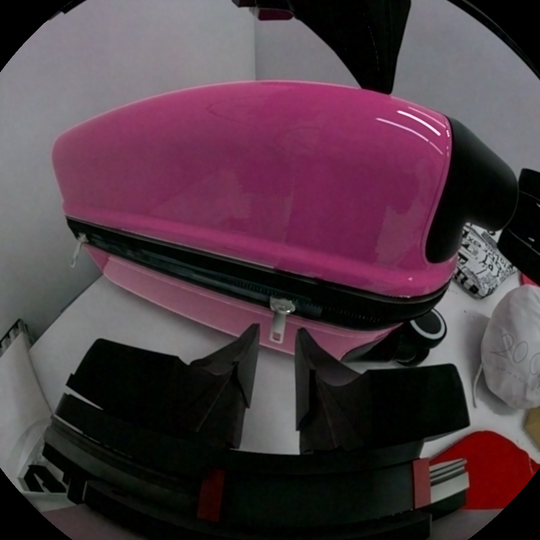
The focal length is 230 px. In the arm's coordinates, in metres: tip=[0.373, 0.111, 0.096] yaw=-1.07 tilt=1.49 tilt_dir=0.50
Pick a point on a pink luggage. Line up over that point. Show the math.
Pink luggage: at (318, 204)
Where the gripper would land: (274, 373)
Gap right in the picture ≈ 0.014 m
Gap up in the picture ≈ 0.012 m
Picture right, in the arm's axes = (cos(yaw), sin(yaw)) = (cos(-1.07), sin(-1.07)) = (0.480, -0.877)
Picture up, in the arm's axes = (-sin(yaw), cos(yaw)) = (0.877, 0.480)
Move = gap right × picture right + gap up × picture up = 0.014 × (0.480, -0.877) + 0.012 × (0.877, 0.480) = (0.017, -0.007) m
Goal = tip + move = (0.373, 0.111) + (0.017, -0.007) = (0.390, 0.104) m
Length of the move = √(0.017² + (-0.007)²) = 0.018 m
Lined up already (within 0.02 m)? 0.018 < 0.02, so yes
